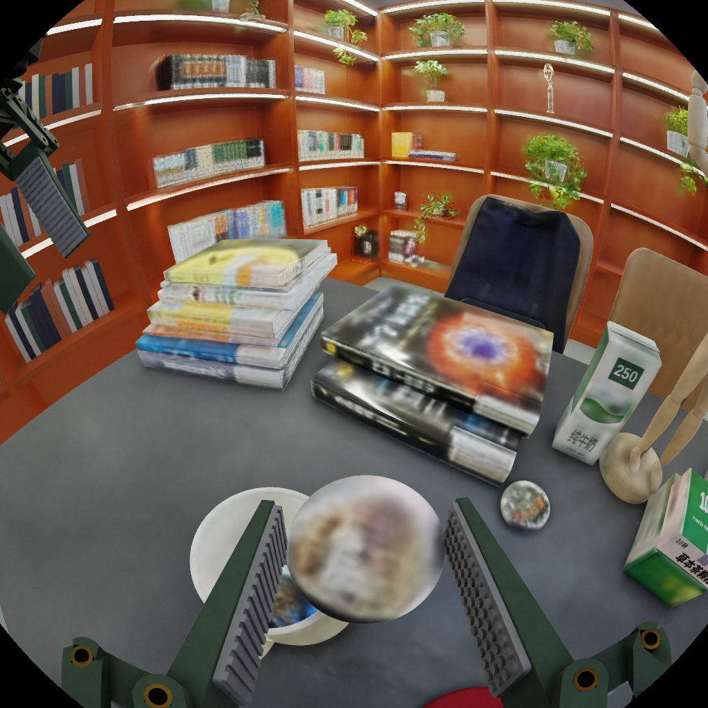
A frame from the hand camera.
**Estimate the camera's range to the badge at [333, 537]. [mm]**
Approx. 98mm.

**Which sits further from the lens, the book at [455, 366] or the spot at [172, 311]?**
The spot at [172, 311].

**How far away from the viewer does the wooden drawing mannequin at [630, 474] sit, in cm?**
Approx. 19.0cm.

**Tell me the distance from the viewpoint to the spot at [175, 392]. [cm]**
Approx. 33.6cm.

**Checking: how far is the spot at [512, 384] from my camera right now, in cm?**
Approx. 26.0cm.

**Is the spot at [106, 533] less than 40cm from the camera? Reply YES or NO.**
YES.

